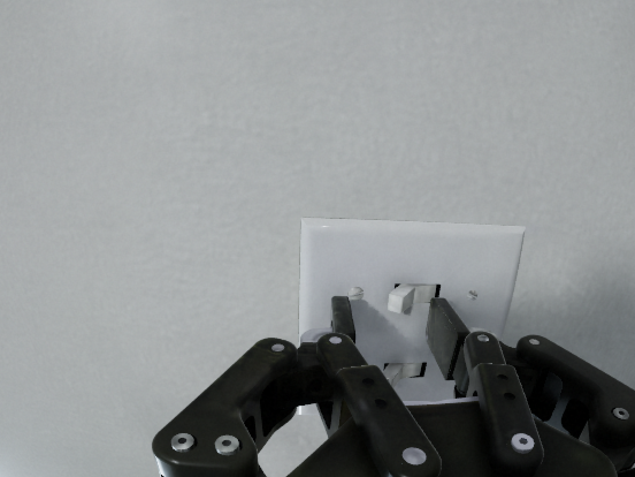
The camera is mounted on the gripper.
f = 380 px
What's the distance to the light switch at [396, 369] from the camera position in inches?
~7 inches
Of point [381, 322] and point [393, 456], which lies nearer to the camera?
point [393, 456]
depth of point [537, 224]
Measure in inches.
~7 inches
